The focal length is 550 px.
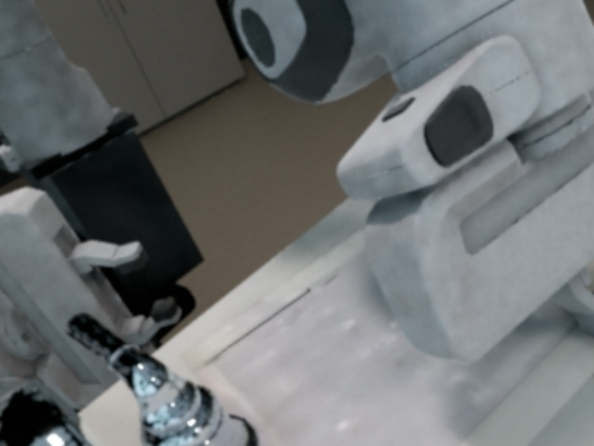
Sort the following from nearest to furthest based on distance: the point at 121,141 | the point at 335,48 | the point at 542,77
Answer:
the point at 542,77
the point at 335,48
the point at 121,141

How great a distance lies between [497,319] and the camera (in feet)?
0.73

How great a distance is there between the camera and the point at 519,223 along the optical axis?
0.753 feet

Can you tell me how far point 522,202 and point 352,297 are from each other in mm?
155

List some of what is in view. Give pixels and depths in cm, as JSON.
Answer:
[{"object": "chrome faucet handle", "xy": [186, 410], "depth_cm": 24.3}]

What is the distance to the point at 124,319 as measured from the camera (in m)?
0.48

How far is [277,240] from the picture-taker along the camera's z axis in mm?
1831

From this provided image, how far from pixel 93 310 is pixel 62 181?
0.44 meters

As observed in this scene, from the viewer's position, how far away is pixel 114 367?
0.823 feet

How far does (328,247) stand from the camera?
0.43m

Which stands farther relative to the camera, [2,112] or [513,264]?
[2,112]

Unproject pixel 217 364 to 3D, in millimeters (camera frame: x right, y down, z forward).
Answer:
(-49, 90, 355)

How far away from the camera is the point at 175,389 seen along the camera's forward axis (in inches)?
9.67

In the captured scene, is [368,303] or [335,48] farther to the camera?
[368,303]

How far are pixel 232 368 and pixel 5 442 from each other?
4.88 inches

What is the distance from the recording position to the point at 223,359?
1.169 ft

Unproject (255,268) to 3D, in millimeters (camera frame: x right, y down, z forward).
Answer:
(-124, 143, 1733)

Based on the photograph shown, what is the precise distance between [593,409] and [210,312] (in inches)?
10.36
